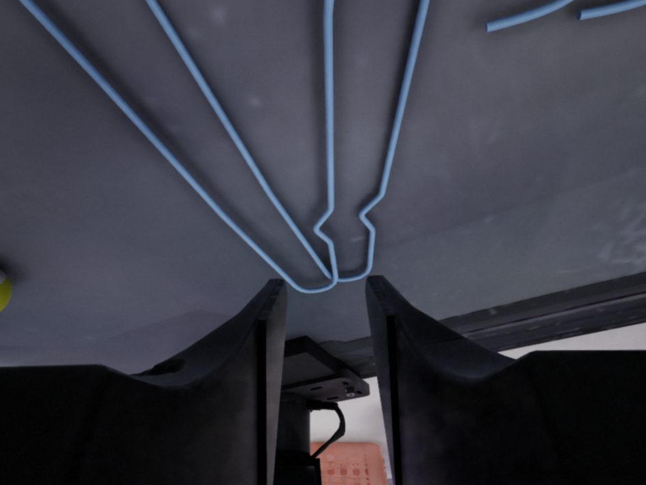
1. Quick one: depth of the blue hanger at (198, 78)? In cm, please. Answer in a sentence.
In camera coordinates, the blue hanger at (198, 78) has a depth of 18.6 cm.
2. Of point (354, 295) and point (293, 355), which has the smaller depth? Answer in a sentence.
Of point (354, 295) and point (293, 355), the shallower in depth is point (354, 295).
3. For this photo, is point (205, 139) or point (605, 453) closer to the camera? Answer in a sentence.
Comparing how far point (205, 139) and point (605, 453) are from the camera, the nearer is point (605, 453).
4. Which sits closer to the camera, point (84, 383) or point (621, 160), in this frame? Answer in a sentence.
Looking at point (84, 383) and point (621, 160), what sits nearer the lens is point (84, 383).
5. Let me know the depth of point (645, 285). In cm, please. Answer in a sentence.
From the lens, point (645, 285) is about 34.0 cm away.
